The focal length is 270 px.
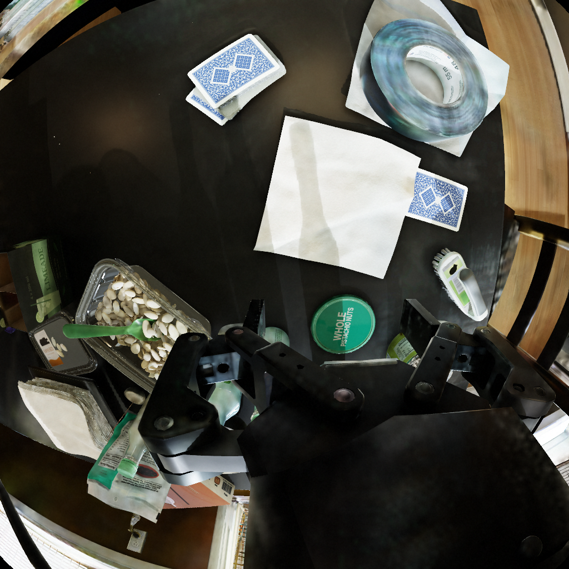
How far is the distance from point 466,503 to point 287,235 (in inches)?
11.76

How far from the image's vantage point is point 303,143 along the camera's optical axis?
0.272 meters

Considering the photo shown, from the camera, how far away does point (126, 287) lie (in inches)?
11.54

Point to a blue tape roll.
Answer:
(383, 56)

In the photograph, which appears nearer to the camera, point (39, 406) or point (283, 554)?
point (283, 554)

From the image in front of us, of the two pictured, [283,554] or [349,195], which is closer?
[283,554]

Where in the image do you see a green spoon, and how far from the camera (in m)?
(75, 334), 0.283 m

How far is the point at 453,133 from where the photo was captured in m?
0.223

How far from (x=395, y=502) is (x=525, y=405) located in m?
0.077

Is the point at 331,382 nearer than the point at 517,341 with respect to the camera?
Yes

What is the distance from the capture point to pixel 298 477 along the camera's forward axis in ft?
0.130

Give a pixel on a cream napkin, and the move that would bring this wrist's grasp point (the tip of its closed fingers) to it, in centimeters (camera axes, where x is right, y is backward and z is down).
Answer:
(353,173), offset (4.8, -11.4, -14.0)

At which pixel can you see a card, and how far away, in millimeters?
(443,192), 290 millimeters

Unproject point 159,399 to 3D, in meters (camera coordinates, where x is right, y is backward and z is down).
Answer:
(-0.038, -0.071, 0.035)

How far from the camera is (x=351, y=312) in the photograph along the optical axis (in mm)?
342

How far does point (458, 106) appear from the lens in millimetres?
210

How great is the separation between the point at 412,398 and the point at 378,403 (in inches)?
0.43

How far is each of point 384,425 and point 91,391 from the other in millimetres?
512

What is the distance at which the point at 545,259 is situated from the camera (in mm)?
488

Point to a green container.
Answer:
[348,333]

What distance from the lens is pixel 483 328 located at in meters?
0.107

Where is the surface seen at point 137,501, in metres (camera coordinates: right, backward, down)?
(-0.202, -0.249, 0.298)
